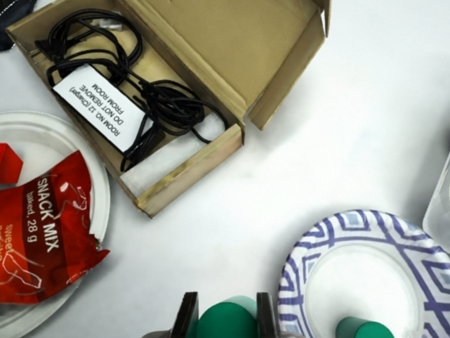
For the gripper to line up with the coiled black cable at 147,88, what vertical move in the gripper's own frame is needed? (in millimeters)

Up 122 mm

For the gripper to line up with the black power cable at 53,48, what vertical move in the gripper's own frame is needed? (in millimeters)

Up 171 mm

Check whether the red chips bag at 18,235 sits less than 500 mm away from the jaw tips. Answer yes or no.

Yes

